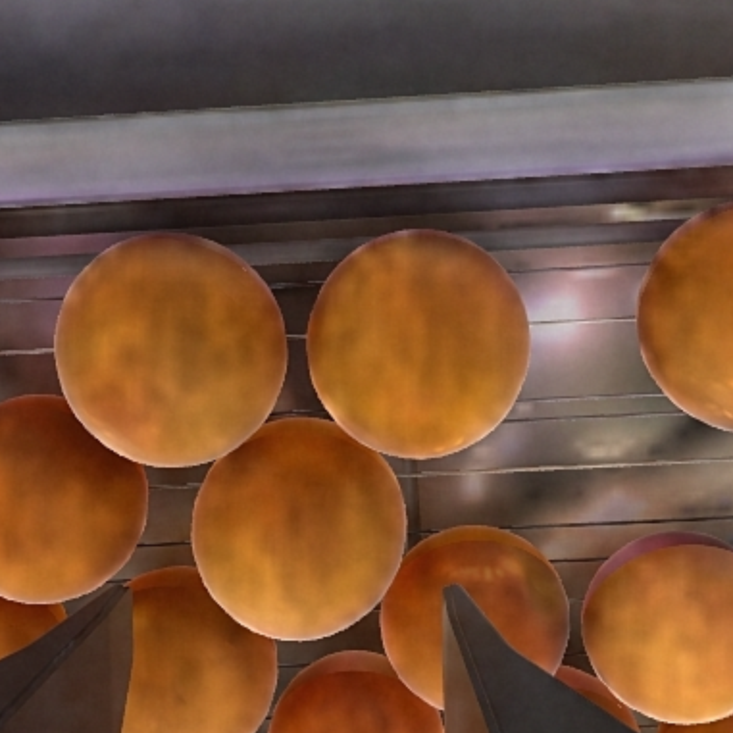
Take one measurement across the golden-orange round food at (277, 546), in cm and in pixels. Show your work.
Physical span ≈ 3.8 cm
Endpoints: (213, 597), (386, 463)
Span in pixels = √((386 - 213)² + (597 - 463)²) = 219 px
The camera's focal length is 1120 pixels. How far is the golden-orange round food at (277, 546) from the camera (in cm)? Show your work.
Depth = focal length × physical span / span in pixels = 1120 × 3.8 / 219 = 19.4 cm
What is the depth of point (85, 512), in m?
0.191
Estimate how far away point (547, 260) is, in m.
0.213
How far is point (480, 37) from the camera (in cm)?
20.3
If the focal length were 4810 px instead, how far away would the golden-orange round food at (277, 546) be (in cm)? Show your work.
Depth = focal length × physical span / span in pixels = 4810 × 3.8 / 219 = 83.5 cm
